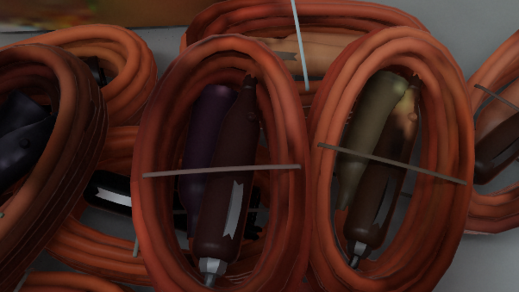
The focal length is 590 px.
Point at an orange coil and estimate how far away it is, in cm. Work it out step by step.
Position in the image: (214, 189)
Edge pixels: (130, 190), (312, 187)
Size in the image = sqrt((312 - 130)**2 + (190 - 187)**2) = 182 px
Actual size ~ 7.6 cm
Distance from the camera = focal length * actual size / size in the image = 590 * 7.6 / 182 = 24.6 cm
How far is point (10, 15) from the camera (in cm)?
35.5
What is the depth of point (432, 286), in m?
0.256
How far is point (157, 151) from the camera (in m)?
0.253
